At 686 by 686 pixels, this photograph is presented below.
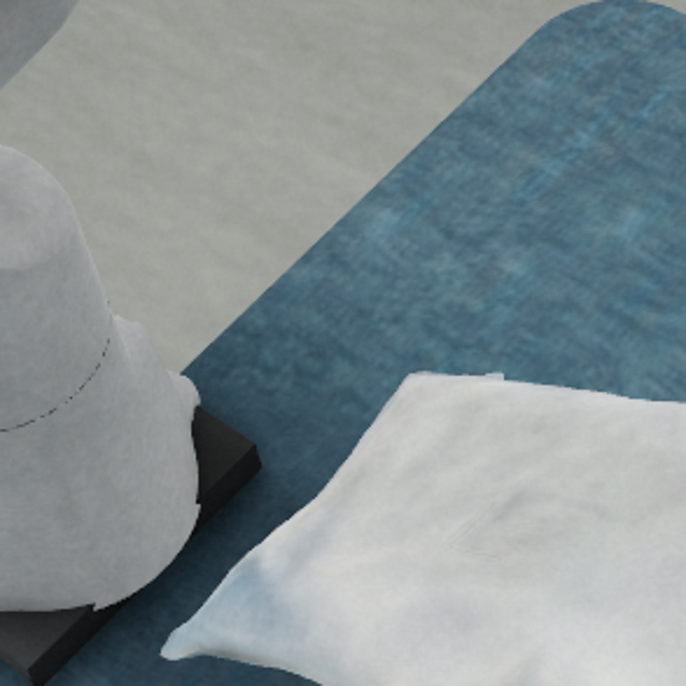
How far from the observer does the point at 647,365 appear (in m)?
0.965

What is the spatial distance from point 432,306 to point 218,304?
3.366 feet

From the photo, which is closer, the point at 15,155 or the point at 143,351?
the point at 15,155

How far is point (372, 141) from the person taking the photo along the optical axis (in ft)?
7.046

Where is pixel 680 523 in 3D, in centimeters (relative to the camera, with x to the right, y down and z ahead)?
(11.4, 6.1, 59.2)

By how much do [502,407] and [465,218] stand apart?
15.29 inches

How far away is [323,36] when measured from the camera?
7.468 ft

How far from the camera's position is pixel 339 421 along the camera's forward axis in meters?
0.967

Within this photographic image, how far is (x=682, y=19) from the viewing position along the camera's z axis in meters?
1.130

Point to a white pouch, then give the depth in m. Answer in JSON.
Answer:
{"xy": [463, 502], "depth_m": 0.632}

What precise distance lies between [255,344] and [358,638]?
43.2cm

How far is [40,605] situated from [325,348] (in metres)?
0.226

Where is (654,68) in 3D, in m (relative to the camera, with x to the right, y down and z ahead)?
(0.194, -0.170, 1.106)

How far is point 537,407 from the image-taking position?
2.182 feet

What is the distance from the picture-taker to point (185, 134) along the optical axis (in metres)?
2.197

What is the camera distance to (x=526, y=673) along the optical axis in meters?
0.559
